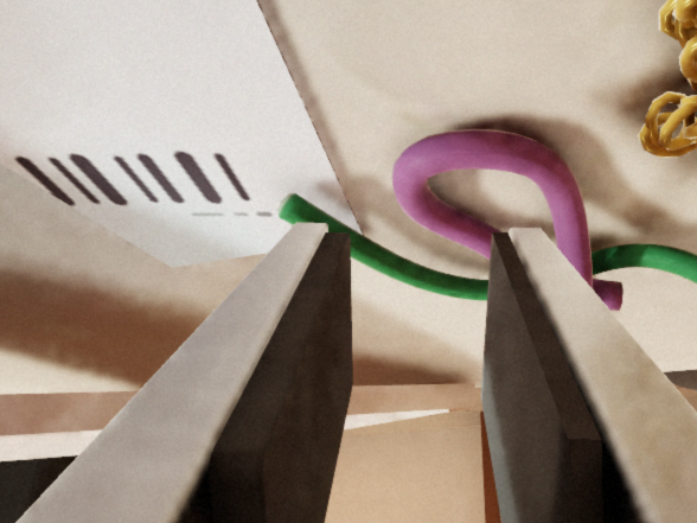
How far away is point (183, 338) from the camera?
0.179 metres

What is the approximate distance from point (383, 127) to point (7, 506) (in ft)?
1.619

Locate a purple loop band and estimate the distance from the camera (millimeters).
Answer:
(535, 159), 84 millimeters

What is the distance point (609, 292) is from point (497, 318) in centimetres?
5.7

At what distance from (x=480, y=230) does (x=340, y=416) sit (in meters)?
0.053

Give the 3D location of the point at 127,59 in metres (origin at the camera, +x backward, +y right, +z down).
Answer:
(-0.082, -0.031, -0.029)

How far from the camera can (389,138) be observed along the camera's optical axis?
92 millimetres

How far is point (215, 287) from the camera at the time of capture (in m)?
0.147

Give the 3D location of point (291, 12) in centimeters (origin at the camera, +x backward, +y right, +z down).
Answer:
(-7.4, -0.7, -3.3)

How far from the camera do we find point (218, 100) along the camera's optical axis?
0.286 ft

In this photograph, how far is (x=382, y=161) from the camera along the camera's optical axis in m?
0.098

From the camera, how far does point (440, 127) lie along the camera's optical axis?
3.50 inches

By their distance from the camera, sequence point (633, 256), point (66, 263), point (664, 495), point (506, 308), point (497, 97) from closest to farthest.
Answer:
point (664, 495)
point (506, 308)
point (497, 97)
point (633, 256)
point (66, 263)

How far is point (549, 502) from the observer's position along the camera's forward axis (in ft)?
0.118

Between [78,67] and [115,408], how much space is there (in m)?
0.081

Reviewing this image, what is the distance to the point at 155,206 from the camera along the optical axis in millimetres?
114

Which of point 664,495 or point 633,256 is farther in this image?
point 633,256

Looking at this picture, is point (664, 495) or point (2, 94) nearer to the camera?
point (664, 495)
